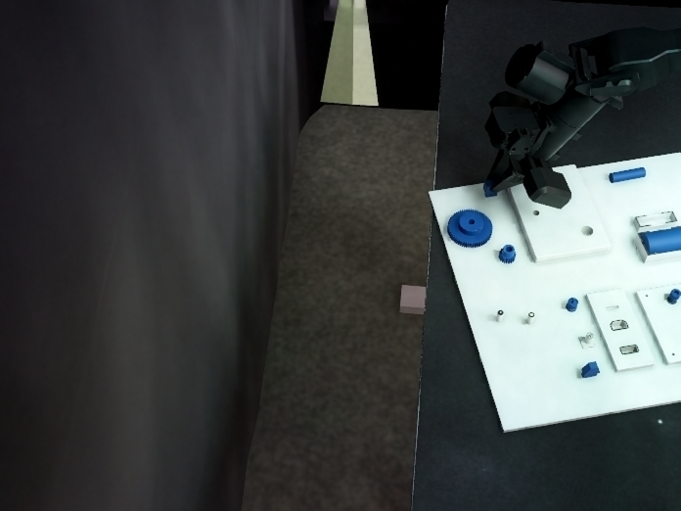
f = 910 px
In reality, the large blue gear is 6 cm wide.
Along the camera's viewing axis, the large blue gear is 126 cm out.
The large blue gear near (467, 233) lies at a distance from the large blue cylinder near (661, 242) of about 26 cm.
